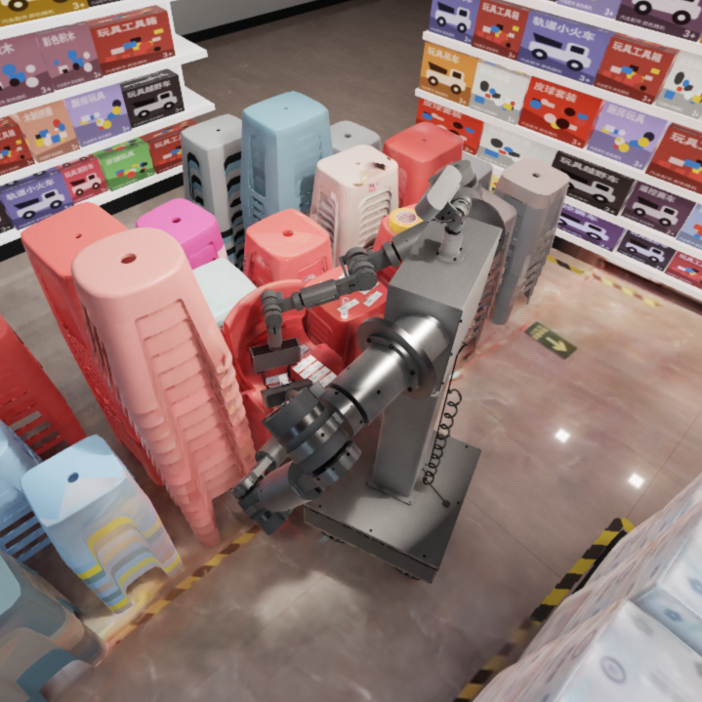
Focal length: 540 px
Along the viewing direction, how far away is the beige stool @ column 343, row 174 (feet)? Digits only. 7.3
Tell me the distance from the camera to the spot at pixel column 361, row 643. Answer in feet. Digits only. 6.7
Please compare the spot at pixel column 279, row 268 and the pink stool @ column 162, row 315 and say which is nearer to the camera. pink stool @ column 162, row 315
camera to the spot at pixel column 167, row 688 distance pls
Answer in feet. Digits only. 6.3
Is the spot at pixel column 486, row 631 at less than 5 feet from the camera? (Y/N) N
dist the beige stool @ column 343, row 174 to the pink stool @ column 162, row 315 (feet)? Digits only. 3.8
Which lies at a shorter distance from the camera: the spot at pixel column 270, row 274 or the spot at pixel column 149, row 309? spot at pixel column 149, row 309
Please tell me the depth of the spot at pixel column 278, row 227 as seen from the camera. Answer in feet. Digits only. 7.5
